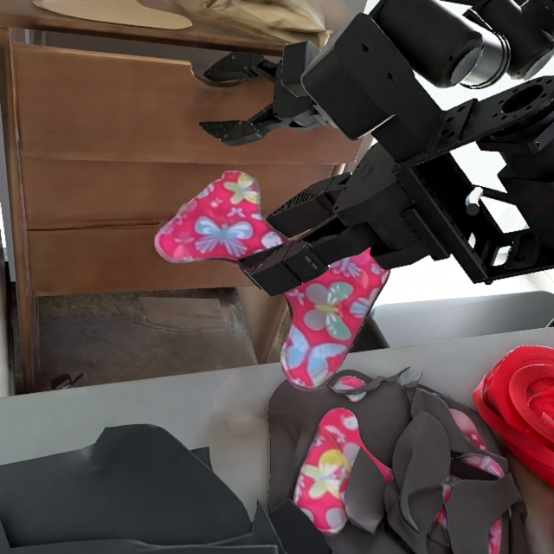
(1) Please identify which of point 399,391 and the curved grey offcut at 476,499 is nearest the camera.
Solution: The curved grey offcut at 476,499.
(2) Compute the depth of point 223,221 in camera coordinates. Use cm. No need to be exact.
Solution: Estimated at 48cm.
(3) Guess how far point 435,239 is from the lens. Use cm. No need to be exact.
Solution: It's about 32cm away.
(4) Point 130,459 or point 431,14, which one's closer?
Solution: That's point 130,459.
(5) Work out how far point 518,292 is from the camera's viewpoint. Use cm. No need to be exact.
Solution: 139cm from the camera.
